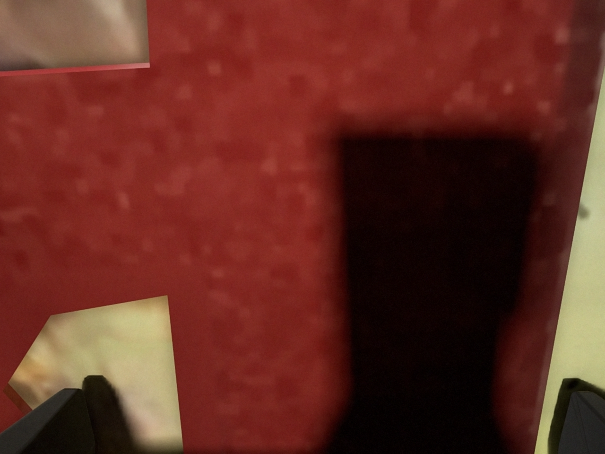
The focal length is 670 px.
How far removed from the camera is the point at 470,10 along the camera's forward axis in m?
0.08

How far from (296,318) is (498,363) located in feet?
0.11

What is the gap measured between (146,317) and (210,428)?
23 millimetres

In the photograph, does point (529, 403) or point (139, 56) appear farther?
point (529, 403)

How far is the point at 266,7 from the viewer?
0.08 metres

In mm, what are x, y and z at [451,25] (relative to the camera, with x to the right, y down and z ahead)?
(18, -24, 80)

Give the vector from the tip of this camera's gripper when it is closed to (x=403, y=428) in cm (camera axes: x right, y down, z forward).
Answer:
(1.4, 0.3, 0.6)

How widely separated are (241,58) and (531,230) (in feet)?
0.15

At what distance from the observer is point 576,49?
82mm

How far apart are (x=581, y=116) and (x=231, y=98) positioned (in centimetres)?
4.5

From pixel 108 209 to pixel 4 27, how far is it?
0.03 metres

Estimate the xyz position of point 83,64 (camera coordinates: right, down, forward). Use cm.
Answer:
(-2.8, -2.1, 8.5)

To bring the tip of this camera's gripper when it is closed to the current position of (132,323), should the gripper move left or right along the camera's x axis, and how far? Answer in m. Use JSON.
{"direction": "left", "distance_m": 0.031}

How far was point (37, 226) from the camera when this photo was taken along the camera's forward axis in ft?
0.31

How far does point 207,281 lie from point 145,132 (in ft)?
0.08

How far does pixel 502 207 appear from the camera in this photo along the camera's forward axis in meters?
0.09

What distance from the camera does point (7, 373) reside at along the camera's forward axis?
4.21 inches

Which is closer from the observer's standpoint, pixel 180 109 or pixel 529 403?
pixel 180 109

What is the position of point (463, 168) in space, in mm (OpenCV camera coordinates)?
(21, -8, 89)

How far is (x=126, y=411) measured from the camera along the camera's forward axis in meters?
0.12

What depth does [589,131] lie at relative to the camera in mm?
87

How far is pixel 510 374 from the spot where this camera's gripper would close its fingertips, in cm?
3.1

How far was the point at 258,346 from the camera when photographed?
0.343 feet

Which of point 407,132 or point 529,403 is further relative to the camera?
point 529,403
